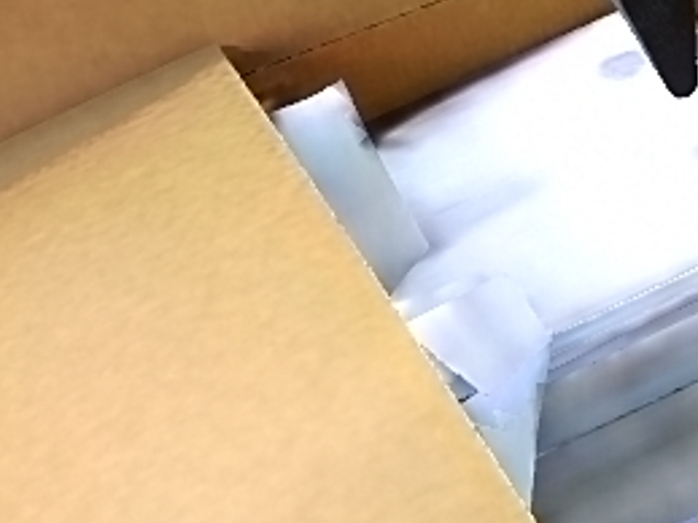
What's the distance from my viewpoint to the spot at pixel (346,41) in cm? Roughly is fine.
Answer: 63 cm.
What's the distance from my viewpoint to the spot at pixel (163,411) in cm? Roughly is fine.
Answer: 46 cm.
What's the distance from my viewpoint to the spot at pixel (109,502) in cm? Roughly is fine.
Answer: 45 cm.
What's the distance from my viewpoint to the spot at pixel (171,33) in cm? Roughly is fine.
Answer: 61 cm.
What's the distance from my viewpoint to the spot at pixel (508,429) in cm? Roughly is fine.
Answer: 51 cm.
